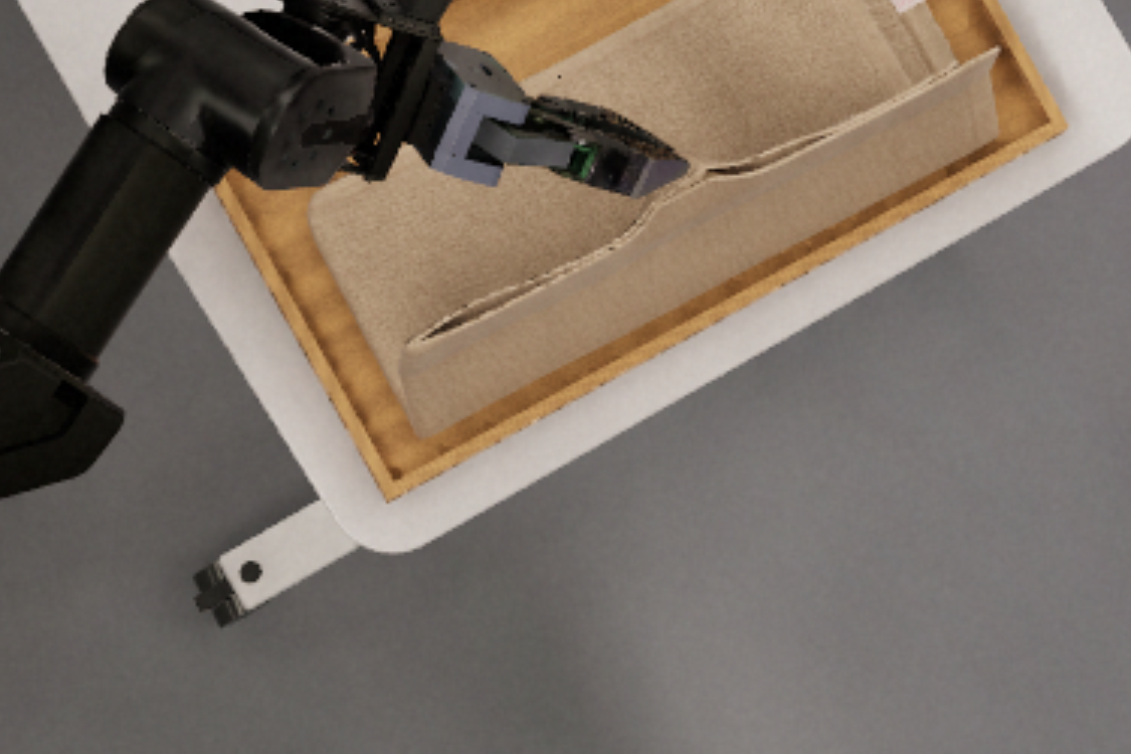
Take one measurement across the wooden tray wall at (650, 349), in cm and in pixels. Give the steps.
Real size ≈ 47.3 cm
Edges: (383, 497), (1055, 128)
Size in pixels = √((1055 − 383)² + (497 − 128)²) = 767 px
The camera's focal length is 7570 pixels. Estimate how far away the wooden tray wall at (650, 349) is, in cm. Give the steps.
Depth = focal length × real size ÷ size in pixels = 7570 × 47.3 ÷ 767 = 466.8 cm
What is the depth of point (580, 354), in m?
4.63
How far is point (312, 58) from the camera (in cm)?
432.5
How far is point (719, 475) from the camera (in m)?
5.44
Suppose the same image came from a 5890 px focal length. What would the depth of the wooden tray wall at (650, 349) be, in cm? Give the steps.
Depth = focal length × real size ÷ size in pixels = 5890 × 47.3 ÷ 767 = 363.2 cm
